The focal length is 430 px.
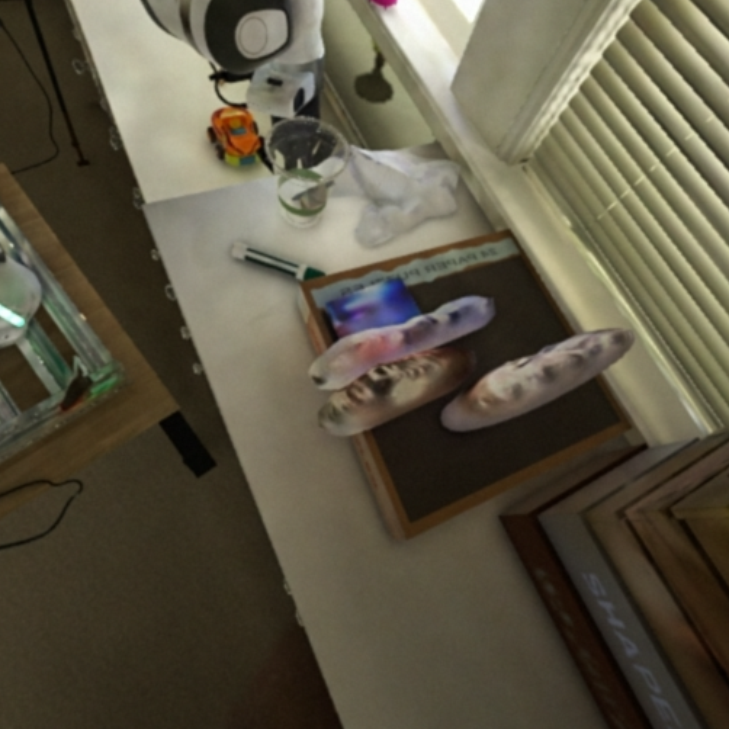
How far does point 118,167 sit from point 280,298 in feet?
5.667

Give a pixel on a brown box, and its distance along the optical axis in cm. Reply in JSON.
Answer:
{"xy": [639, 728], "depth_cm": 39.1}

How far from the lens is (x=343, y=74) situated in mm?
886

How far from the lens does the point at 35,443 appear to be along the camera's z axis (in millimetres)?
668

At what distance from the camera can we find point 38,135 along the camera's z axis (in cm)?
174.9

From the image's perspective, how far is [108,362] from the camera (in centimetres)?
69.8

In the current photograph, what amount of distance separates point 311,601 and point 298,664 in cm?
112.3

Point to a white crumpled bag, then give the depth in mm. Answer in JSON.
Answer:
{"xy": [418, 198], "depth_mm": 604}

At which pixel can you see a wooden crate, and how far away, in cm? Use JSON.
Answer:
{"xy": [696, 551], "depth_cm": 29.3}

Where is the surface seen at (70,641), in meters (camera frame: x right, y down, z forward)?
(-0.821, 0.767, 1.213)

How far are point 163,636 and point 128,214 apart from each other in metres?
1.507

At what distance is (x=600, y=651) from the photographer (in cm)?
40.3

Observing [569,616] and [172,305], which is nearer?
[569,616]

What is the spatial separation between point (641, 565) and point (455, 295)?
316 millimetres

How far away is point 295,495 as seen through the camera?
449mm

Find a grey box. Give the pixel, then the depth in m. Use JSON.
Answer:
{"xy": [636, 651], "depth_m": 0.371}

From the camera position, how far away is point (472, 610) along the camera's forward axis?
44.7cm

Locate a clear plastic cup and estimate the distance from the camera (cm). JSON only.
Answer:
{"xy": [299, 154], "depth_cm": 53.0}

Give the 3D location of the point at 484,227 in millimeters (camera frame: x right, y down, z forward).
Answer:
(176, -204, 637)

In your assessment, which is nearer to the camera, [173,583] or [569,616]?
[569,616]

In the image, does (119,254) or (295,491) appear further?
(119,254)

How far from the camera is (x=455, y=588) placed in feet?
1.480
